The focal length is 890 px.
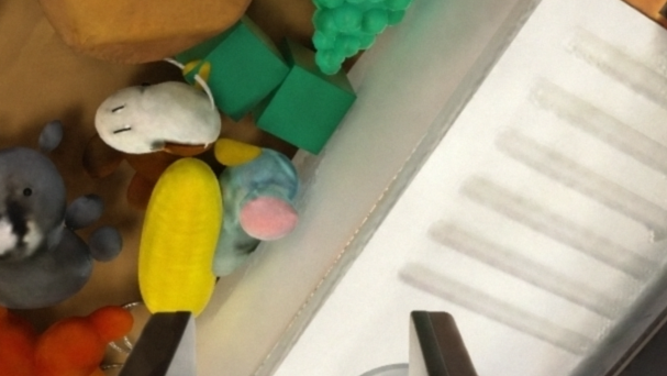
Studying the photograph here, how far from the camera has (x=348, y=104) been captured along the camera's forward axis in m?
0.341

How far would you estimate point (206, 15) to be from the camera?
0.278 m

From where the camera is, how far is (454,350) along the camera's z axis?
13.0 cm

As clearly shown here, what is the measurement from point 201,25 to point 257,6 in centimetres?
6.9

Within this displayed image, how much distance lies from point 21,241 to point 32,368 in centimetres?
7.1

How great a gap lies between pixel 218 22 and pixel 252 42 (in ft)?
0.125

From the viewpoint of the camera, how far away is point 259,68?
0.326 meters

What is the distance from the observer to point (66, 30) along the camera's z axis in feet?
0.870

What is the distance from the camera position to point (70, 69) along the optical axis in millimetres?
333

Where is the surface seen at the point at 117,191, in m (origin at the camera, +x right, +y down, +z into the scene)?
(-0.090, 0.001, 0.367)

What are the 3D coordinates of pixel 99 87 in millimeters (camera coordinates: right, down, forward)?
(-90, -39, 340)

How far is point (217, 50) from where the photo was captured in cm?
31.6

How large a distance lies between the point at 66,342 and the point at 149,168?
3.04 inches

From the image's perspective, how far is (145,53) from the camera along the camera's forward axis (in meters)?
0.283

